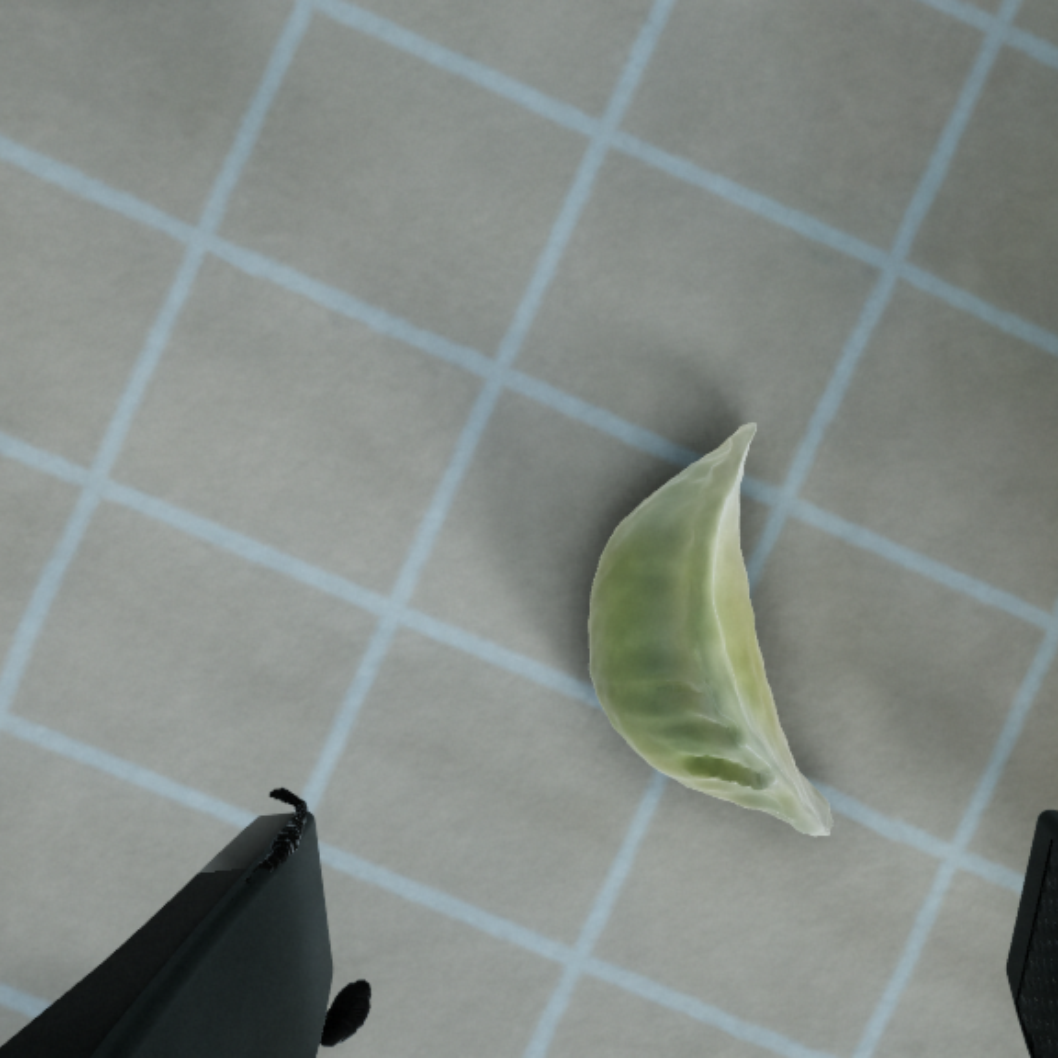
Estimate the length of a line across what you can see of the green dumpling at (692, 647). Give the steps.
Actual size ≈ 2.4 cm
Endpoints: (589, 667), (756, 635)
Apparent size = sqrt((756 - 589)^2 + (667 - 635)^2) = 170 px
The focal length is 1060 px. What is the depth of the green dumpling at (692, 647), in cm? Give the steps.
Depth = focal length * actual size / apparent size = 1060 * 2.4 / 170 = 15.0 cm
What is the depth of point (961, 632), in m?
0.165
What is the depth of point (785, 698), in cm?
16.4
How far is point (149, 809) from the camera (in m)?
0.162
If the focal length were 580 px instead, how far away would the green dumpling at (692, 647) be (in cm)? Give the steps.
Depth = focal length * actual size / apparent size = 580 * 2.4 / 170 = 8.2 cm
